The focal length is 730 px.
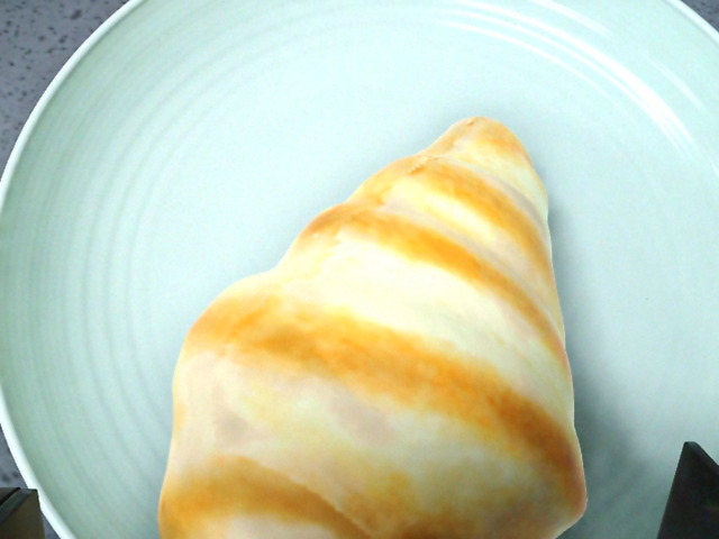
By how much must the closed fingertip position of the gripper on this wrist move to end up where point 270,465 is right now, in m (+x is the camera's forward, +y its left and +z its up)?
(0.002, 0.014, 0.008)

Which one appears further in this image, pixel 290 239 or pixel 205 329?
pixel 290 239

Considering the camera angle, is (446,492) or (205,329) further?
(205,329)

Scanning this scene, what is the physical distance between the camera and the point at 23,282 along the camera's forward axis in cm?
16.9

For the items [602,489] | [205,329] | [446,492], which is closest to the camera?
[446,492]

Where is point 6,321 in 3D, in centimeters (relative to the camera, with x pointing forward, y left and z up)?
(16.2, 7.9, -1.2)

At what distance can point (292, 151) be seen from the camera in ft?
0.661

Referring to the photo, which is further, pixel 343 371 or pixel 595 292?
pixel 595 292

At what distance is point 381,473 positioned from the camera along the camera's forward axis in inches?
4.45

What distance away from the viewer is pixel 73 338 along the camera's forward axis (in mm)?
174

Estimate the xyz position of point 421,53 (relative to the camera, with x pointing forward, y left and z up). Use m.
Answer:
(0.212, -0.018, 0.063)

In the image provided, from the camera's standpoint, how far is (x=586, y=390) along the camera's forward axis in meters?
0.177

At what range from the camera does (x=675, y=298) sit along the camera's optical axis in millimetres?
184

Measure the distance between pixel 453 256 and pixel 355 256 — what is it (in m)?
0.018

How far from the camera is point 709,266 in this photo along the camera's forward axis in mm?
185

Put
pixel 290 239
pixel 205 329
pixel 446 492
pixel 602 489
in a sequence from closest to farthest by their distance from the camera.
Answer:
pixel 446 492 → pixel 205 329 → pixel 602 489 → pixel 290 239

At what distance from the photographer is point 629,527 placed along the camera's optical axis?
161 millimetres

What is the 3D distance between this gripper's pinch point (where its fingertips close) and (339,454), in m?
0.010

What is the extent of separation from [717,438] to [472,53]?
0.122 m

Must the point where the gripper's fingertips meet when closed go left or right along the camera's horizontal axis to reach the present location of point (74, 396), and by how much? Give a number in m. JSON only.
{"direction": "left", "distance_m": 0.065}

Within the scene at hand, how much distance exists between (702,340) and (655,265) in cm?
2.2

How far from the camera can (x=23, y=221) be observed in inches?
6.81

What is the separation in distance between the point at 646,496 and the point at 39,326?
145mm

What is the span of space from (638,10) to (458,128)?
0.207 ft

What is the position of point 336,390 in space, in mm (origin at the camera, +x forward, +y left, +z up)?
(117, 4, -19)
